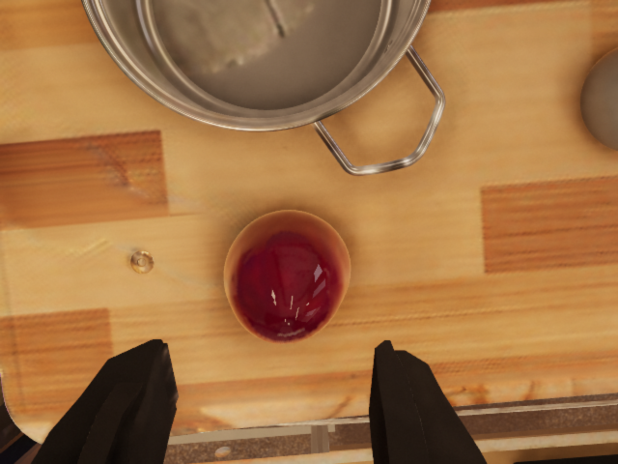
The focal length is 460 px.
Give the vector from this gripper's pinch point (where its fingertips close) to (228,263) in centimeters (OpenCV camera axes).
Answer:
(-1.5, -2.6, 2.4)

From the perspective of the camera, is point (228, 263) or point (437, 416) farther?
point (228, 263)

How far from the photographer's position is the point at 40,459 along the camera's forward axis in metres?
0.084

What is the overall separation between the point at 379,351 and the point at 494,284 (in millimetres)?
71

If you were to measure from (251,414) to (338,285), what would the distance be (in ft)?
0.221

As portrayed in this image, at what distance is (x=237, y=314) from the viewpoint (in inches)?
5.07

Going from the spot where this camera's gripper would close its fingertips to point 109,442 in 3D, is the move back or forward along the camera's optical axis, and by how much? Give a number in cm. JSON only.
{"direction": "back", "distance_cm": 3.1}

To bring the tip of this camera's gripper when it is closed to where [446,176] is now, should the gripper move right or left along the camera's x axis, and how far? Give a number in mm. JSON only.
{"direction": "right", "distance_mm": 57}

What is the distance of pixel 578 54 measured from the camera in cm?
15.2

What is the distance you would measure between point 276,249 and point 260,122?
0.036m

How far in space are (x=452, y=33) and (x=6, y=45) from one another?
5.90 inches

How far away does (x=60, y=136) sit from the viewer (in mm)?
156

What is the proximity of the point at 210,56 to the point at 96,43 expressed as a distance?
0.039m

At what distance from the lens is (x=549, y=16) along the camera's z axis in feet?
0.497

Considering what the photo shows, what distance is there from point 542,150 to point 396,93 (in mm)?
53

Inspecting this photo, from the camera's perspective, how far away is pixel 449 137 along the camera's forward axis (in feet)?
0.508

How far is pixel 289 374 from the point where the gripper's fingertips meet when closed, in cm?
4.8

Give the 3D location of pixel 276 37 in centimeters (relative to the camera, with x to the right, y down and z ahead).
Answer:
(-1.1, -6.5, 15.2)

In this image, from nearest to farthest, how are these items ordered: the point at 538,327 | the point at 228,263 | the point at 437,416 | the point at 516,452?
1. the point at 437,416
2. the point at 228,263
3. the point at 538,327
4. the point at 516,452

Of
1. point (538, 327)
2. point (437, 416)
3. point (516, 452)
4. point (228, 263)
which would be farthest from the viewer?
point (516, 452)

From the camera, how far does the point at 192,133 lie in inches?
6.11

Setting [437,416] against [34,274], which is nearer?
[437,416]

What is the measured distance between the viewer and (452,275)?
0.519 ft

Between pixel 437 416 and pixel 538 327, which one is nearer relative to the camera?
pixel 437 416

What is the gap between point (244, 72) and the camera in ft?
0.501

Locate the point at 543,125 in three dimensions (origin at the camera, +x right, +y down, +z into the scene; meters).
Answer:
(0.079, -0.036, 0.154)

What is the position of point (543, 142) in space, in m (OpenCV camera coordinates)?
(0.079, -0.030, 0.155)
